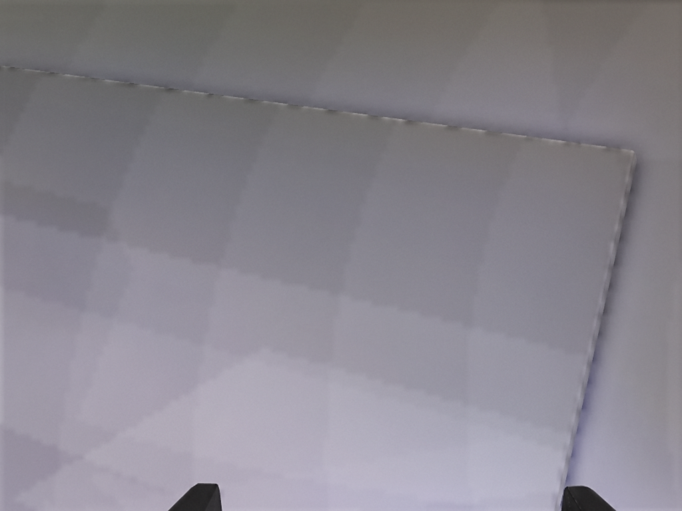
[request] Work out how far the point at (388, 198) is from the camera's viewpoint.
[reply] 0.242 meters
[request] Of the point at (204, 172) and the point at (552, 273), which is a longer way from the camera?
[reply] the point at (204, 172)
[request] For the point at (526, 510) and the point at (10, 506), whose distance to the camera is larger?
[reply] the point at (10, 506)
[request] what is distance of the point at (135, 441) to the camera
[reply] 0.264 meters
